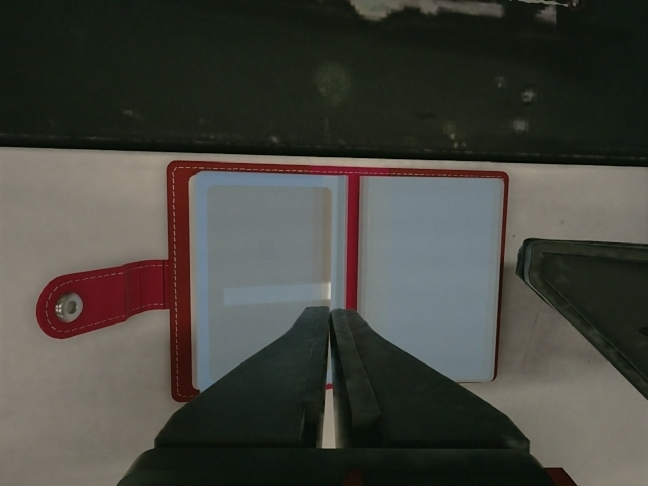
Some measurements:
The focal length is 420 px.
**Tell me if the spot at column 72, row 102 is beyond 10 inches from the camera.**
No

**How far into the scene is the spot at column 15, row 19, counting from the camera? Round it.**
Around 6 inches

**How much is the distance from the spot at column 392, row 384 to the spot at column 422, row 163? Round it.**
Around 6 inches

